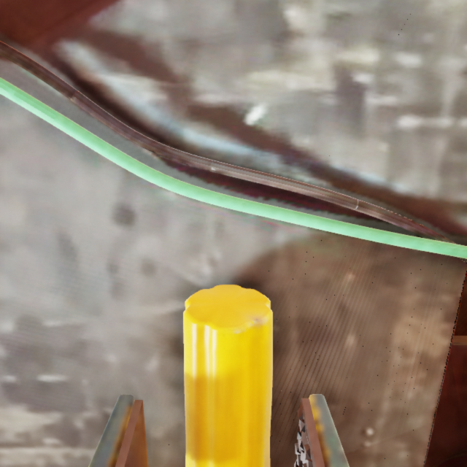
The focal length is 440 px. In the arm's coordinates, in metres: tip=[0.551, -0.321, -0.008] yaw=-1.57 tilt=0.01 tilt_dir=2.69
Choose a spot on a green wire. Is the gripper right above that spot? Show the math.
Green wire: at (81, 131)
Where the gripper would land: (223, 392)
Gap right in the image ~ -0.032 m
Gap up in the image ~ 0.080 m
Image right, in the arm's axes = (cos(yaw), sin(yaw)) = (cos(-1.57), sin(-1.57)) = (0.001, -1.000)
Image up, in the arm's axes = (-sin(yaw), cos(yaw)) = (1.000, 0.001)
Move = gap right * image right + gap up * image up = -0.032 * (0.001, -1.000) + 0.080 * (1.000, 0.001) = (0.080, 0.032) m
Target = tip + move = (0.551, -0.321) + (0.080, 0.032) = (0.631, -0.289) m
Length of the move = sqrt(0.080**2 + 0.032**2) = 0.086 m
Lined up (within 0.02 m)? 0.086 >= 0.02, so no
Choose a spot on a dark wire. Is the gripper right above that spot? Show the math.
Dark wire: at (209, 163)
Where the gripper would land: (223, 392)
Gap right in the image ~ -0.003 m
Gap up in the image ~ 0.072 m
Image right, in the arm's axes = (cos(yaw), sin(yaw)) = (cos(-1.57), sin(-1.57)) = (0.001, -1.000)
Image up, in the arm's axes = (-sin(yaw), cos(yaw)) = (1.000, 0.001)
Move = gap right * image right + gap up * image up = -0.003 * (0.001, -1.000) + 0.072 * (1.000, 0.001) = (0.072, 0.003) m
Target = tip + move = (0.551, -0.321) + (0.072, 0.003) = (0.623, -0.318) m
Length of the move = sqrt(0.072**2 + 0.003**2) = 0.072 m
Lined up (within 0.02 m)? 0.072 >= 0.02, so no
